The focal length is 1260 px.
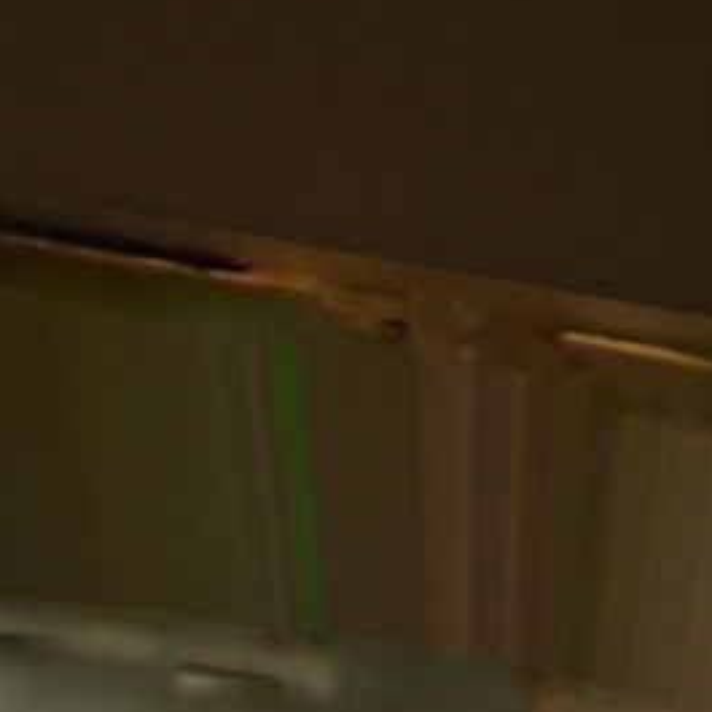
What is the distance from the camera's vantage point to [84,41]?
1.615ft

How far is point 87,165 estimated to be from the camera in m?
0.563

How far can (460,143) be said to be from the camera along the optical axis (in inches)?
21.38

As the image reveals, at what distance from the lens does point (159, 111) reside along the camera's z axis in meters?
0.529

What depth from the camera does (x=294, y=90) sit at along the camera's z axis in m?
0.516

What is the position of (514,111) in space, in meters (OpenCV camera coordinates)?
(0.060, -0.094, 0.524)

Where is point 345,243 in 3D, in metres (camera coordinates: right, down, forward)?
(-0.007, -0.052, 0.613)

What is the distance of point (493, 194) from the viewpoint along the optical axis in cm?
57.4

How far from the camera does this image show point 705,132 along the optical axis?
53.4 centimetres

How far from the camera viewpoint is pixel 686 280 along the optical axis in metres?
0.634

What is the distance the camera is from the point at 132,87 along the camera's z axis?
51.6 cm
